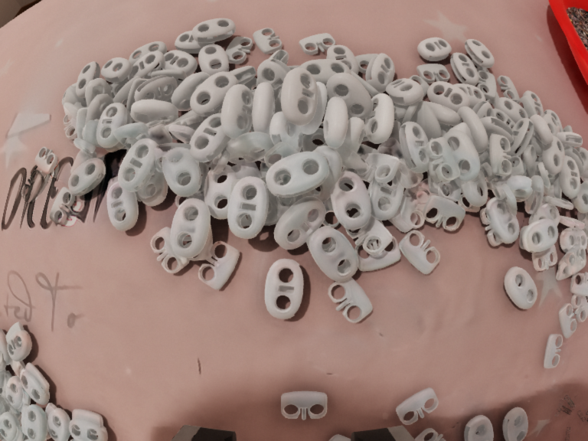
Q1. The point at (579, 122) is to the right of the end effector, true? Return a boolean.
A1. true

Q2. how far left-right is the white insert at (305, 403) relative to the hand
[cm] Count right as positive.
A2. +0.4

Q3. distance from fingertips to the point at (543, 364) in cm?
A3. 12.8

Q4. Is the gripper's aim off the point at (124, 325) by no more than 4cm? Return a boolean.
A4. false

